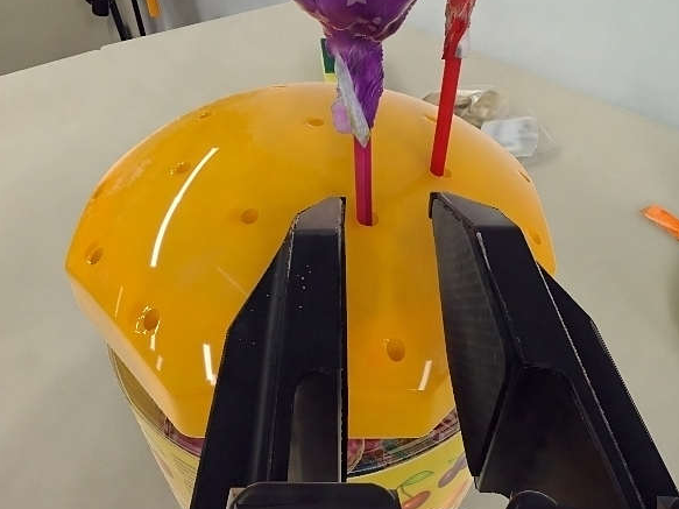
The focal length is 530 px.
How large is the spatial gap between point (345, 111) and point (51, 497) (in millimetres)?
305

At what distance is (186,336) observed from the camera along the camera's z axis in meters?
0.123

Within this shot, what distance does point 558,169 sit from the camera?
20.91 inches

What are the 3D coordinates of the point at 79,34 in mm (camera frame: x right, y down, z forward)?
(-561, -476, 1168)

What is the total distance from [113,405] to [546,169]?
44.2cm

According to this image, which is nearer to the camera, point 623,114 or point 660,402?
point 660,402

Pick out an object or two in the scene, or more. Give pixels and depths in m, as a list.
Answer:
- purple lollipop (367, 0): 0.083 m

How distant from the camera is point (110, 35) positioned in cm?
120.7

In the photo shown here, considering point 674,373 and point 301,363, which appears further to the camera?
point 674,373

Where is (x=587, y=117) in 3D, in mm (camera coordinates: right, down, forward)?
(291, -161, 608)

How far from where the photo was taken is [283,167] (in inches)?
5.45

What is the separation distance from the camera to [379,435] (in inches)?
5.11

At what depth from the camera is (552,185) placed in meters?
0.511

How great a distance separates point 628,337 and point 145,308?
0.358m

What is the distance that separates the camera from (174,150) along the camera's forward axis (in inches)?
6.08

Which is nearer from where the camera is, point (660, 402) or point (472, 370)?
point (472, 370)

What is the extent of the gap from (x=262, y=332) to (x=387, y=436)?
74mm

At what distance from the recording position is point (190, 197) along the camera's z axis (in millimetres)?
138
